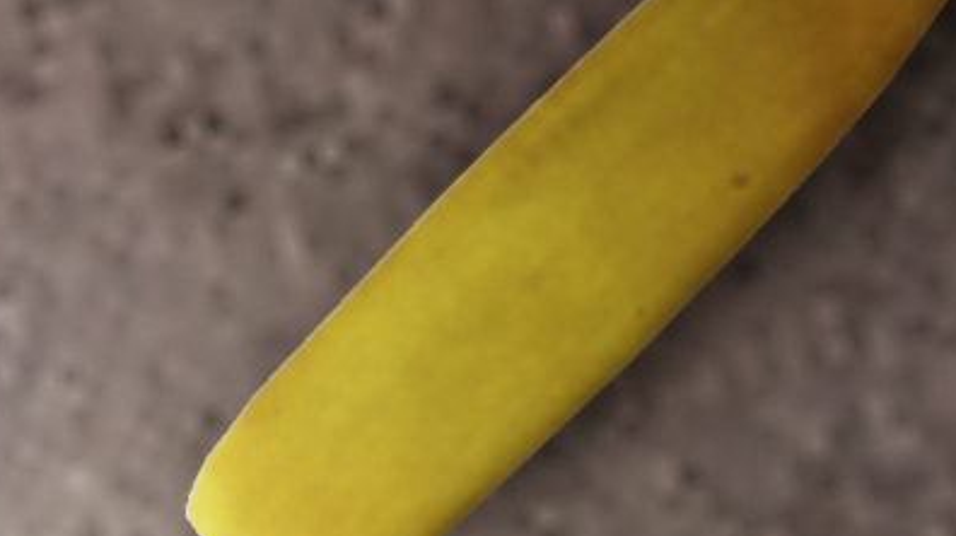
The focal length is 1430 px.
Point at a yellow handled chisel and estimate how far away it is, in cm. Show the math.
Location: (356, 493)
Edge pixels: (536, 102), (712, 278)
Size in pixels = √((712 − 536)² + (278 − 102)²) = 249 px
Actual size ≈ 3.1 cm
Distance from the camera = focal length × actual size / size in pixels = 1430 × 3.1 / 249 = 17.8 cm
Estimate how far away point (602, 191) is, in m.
0.172
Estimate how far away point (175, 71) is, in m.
0.210
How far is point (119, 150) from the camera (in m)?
0.211
